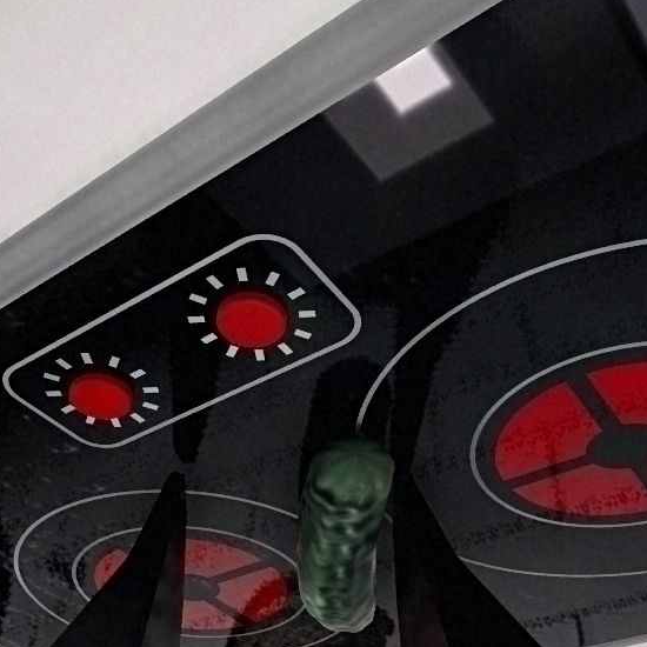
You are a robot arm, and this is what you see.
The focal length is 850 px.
Query: Which of the green cucumber at [335, 546] and pixel [499, 298] is the camera farther from?
Result: The green cucumber at [335, 546]
Query: Estimate depth: pixel [171, 358]. No need to be exact. Say it as you would aloud.
Result: Fifteen centimetres
Query: Estimate how far from the lens pixel [474, 89] is. No need to be exact. Say it as you would aloud.
Result: Eleven centimetres
Query: Where along the depth axis is pixel [119, 247], counting from the camera? No need to be exact. Say it as you would aloud.
Result: Thirteen centimetres
Query: Looking at this photo, is pixel [512, 522] farther from the camera than pixel [475, 364]?
Result: Yes
Query: Estimate how far from the lens pixel [272, 397] is. No need to be exact. Say it as you would aloud.
Result: Sixteen centimetres
Query: How far does pixel [499, 298] sit from the green cucumber at [335, 546]? No need to be exact. Say it as you would aloud.
Result: Six centimetres
Query: How far apart, point to point, are pixel [272, 397] and pixel [475, 364]? No need to be exact. Say it as you would aloud.
Result: Four centimetres
